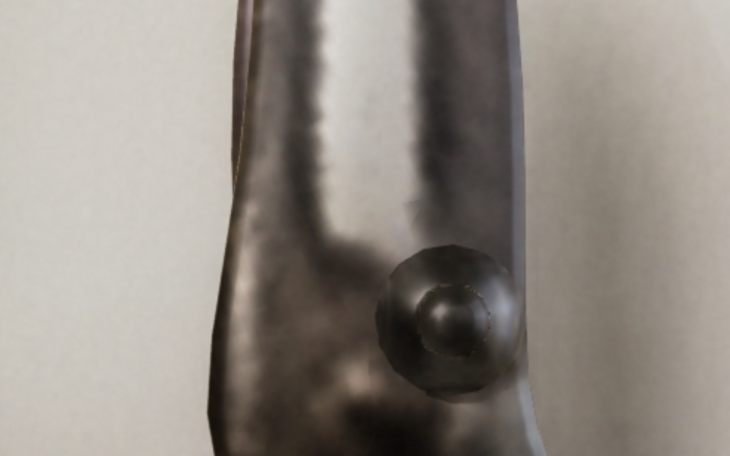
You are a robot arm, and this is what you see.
- point (421, 329) range from camera: 82mm.
- farther target (point (541, 258), point (299, 199)): Point (541, 258).
- point (147, 313) camera depth: 140mm.
